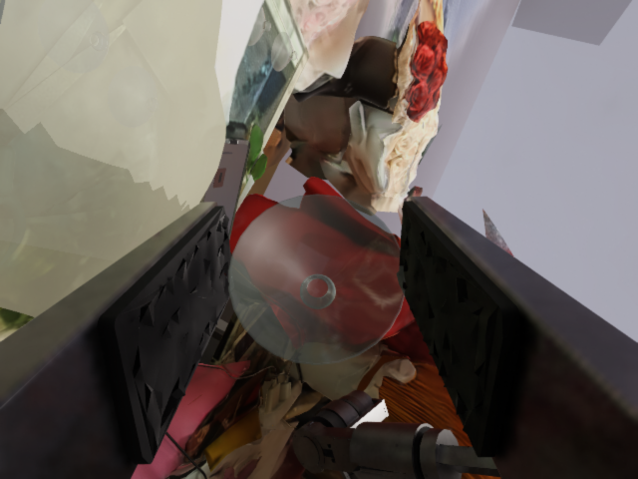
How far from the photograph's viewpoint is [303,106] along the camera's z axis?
4.034 feet

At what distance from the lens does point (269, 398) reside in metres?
0.911

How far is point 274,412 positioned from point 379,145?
30.27 inches

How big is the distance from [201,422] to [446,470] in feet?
1.705

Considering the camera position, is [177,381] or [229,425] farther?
[229,425]

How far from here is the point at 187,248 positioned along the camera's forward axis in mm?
64

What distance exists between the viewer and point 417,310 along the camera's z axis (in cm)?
7.6

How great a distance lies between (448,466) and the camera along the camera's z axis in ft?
1.332

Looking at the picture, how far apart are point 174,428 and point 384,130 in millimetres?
885

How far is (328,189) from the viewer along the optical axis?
95.9 cm

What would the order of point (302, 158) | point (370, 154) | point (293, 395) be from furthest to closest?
point (302, 158) → point (370, 154) → point (293, 395)

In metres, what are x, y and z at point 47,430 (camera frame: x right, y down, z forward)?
(-0.025, 0.017, 0.034)

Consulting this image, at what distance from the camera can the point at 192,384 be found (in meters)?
0.736

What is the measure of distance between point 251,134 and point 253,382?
0.637 metres

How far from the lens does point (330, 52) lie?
839mm

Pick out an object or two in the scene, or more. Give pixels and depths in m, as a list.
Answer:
- clear suction cup [284,278]: 0.096 m
- red rose bouquet [367,82]: 0.916 m

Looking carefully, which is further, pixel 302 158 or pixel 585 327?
pixel 302 158

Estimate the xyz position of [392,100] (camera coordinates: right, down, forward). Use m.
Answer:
(0.189, -0.358, 0.954)
